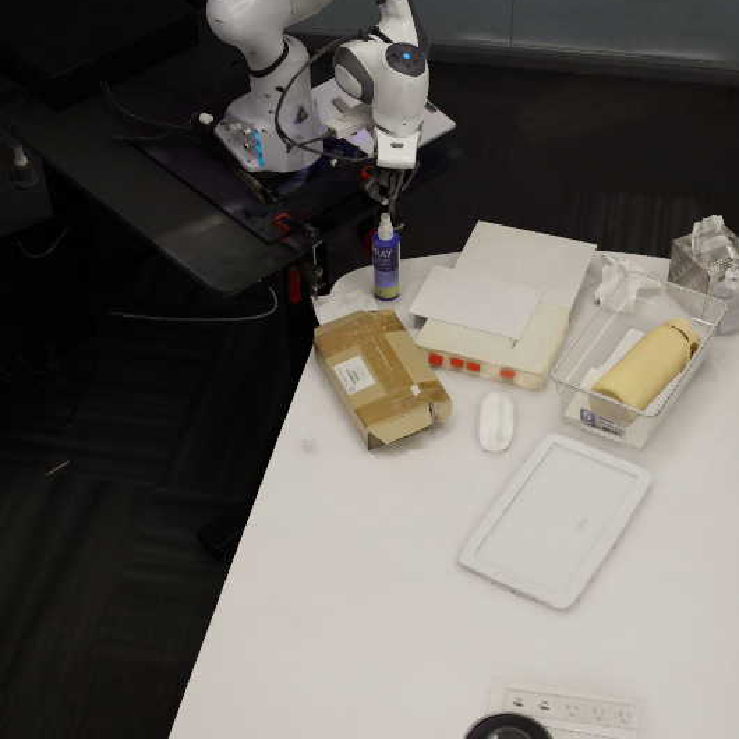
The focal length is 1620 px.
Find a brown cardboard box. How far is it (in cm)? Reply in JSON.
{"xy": [367, 363], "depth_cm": 284.3}
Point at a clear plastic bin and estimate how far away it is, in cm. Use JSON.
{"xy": [612, 335], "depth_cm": 294.4}
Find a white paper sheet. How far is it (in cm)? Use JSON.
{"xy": [495, 308], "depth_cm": 297.1}
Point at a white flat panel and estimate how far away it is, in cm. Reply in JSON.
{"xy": [541, 541], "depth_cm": 261.2}
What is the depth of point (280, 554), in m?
2.60
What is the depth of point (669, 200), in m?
4.45
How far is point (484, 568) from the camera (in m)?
2.57
